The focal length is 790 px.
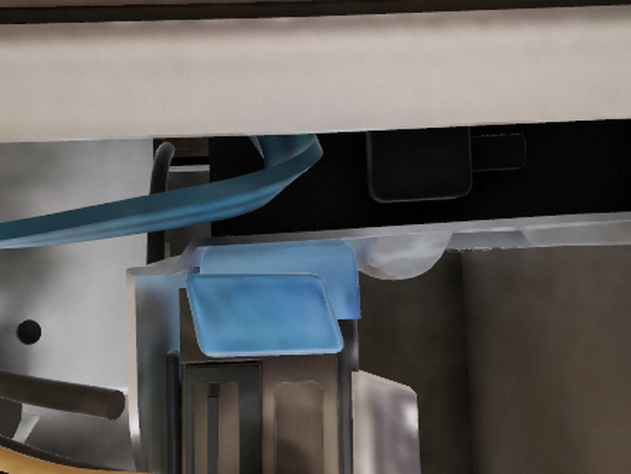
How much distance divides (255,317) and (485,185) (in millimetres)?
52

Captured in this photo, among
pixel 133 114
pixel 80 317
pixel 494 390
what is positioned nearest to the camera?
pixel 133 114

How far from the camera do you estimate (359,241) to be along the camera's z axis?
99mm

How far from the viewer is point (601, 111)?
0.073 metres

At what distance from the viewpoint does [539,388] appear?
172mm

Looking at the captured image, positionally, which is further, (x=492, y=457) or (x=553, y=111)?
(x=492, y=457)

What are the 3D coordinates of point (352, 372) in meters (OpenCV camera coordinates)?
(0.004, 0.015, 0.089)

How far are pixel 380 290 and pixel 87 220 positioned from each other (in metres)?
0.168

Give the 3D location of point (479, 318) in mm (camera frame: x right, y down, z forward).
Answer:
(45, 22, 221)

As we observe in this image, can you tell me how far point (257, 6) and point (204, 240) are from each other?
0.99 inches

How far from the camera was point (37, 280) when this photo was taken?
139 mm

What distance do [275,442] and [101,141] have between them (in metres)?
0.074

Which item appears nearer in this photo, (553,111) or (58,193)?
(553,111)

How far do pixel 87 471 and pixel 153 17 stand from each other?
0.153 ft

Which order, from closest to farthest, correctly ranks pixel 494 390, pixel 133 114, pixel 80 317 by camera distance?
pixel 133 114, pixel 80 317, pixel 494 390

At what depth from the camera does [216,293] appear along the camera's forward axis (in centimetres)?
7.9

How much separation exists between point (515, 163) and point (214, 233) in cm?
4.4

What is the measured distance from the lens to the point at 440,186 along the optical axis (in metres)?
0.108

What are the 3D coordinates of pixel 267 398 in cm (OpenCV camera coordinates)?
(-0.5, 1.8, 8.7)

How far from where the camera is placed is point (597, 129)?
118 millimetres

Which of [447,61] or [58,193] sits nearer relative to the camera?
[447,61]

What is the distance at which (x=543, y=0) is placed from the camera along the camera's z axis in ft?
0.250

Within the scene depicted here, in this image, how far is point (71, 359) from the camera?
5.46 inches
